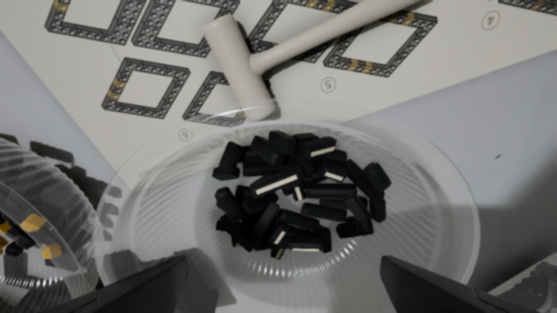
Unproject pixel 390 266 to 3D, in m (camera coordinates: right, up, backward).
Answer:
(0.045, -0.044, -0.099)

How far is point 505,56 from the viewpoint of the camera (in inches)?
4.84

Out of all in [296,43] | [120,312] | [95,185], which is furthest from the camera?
[95,185]

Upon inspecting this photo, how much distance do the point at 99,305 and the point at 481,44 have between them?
0.182m

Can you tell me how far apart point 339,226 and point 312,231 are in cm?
1.8

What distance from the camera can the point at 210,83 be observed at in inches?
5.04

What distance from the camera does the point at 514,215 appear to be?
0.565 ft

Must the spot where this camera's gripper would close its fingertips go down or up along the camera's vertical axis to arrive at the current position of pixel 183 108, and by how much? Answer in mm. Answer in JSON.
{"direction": "up", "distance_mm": 74}

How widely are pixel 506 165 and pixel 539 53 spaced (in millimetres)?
67

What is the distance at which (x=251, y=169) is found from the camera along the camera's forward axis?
136 millimetres

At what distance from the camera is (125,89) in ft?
0.422

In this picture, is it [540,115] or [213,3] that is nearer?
[213,3]

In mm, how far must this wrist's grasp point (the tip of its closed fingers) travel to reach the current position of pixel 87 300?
69

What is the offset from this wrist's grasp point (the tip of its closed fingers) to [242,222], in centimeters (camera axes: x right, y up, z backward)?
(-2.5, 0.6, -4.4)

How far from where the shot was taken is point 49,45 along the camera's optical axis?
0.118 meters

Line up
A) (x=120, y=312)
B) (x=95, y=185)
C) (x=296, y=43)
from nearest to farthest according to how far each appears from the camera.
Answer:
(x=120, y=312), (x=296, y=43), (x=95, y=185)

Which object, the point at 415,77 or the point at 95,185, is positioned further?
the point at 95,185

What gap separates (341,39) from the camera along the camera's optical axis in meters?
0.119

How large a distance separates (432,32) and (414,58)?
13mm

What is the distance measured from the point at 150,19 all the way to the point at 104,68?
0.035m

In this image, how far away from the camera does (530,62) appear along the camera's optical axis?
0.413 ft

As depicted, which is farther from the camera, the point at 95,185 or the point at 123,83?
the point at 95,185

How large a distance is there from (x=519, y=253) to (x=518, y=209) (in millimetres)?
48

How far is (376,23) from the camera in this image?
0.116 meters

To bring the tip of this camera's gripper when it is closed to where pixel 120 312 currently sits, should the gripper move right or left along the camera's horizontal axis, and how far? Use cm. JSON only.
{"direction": "left", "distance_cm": 4.6}

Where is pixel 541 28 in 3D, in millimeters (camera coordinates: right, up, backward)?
(126, 62, -117)

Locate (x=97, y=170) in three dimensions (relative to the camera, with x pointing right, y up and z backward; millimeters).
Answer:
(-114, -9, -154)
